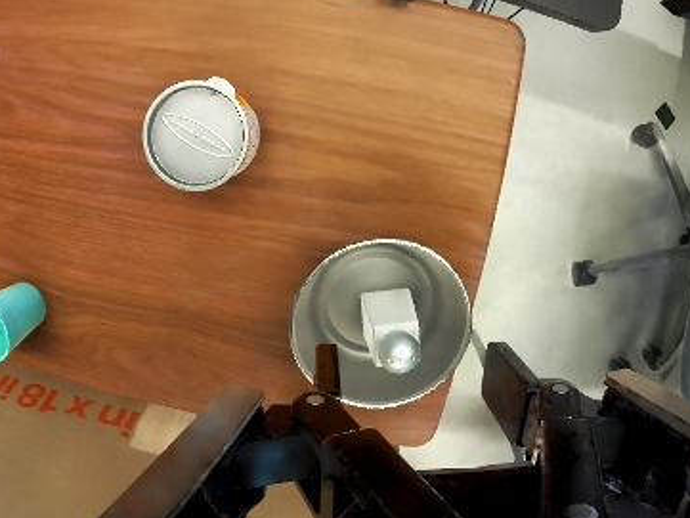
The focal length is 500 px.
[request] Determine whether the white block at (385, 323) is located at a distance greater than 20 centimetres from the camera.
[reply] Yes
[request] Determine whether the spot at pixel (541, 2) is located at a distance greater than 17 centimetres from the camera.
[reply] Yes
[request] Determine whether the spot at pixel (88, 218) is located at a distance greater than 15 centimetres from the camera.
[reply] Yes
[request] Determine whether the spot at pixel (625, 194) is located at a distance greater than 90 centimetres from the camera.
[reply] Yes
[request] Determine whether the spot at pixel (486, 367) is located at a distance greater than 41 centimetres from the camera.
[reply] No
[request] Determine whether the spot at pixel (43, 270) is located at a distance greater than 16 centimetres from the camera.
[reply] Yes
